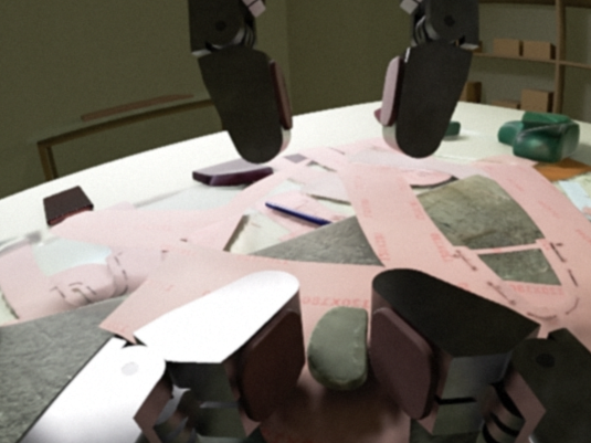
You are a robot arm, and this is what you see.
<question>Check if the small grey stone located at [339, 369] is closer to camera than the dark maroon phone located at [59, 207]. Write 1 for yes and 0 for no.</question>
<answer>1</answer>
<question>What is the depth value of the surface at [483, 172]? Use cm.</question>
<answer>41.6</answer>
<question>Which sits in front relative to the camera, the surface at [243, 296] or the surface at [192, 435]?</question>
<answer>surface at [192, 435]</answer>
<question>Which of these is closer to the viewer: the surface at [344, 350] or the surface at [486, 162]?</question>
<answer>surface at [344, 350]</answer>
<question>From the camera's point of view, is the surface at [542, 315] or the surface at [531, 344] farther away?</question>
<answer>surface at [542, 315]</answer>
